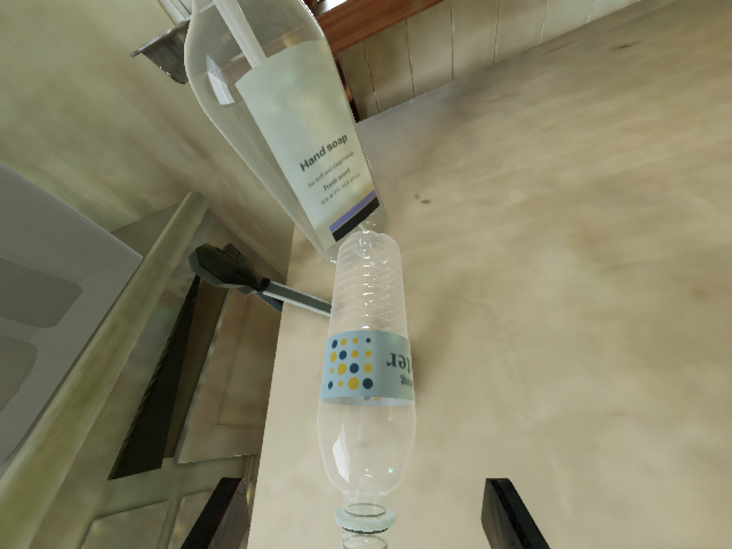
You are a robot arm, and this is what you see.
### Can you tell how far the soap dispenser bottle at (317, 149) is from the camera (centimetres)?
About 15.4 centimetres.

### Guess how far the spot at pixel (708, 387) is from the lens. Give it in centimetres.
About 12.2 centimetres.

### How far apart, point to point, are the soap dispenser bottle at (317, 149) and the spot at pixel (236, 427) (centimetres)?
About 65.1 centimetres.

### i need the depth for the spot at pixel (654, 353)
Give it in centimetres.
About 13.6 centimetres.

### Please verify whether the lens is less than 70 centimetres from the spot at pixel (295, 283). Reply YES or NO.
YES.

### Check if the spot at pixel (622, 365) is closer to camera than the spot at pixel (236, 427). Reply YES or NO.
YES.

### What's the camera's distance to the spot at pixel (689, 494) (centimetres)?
About 10.7 centimetres.

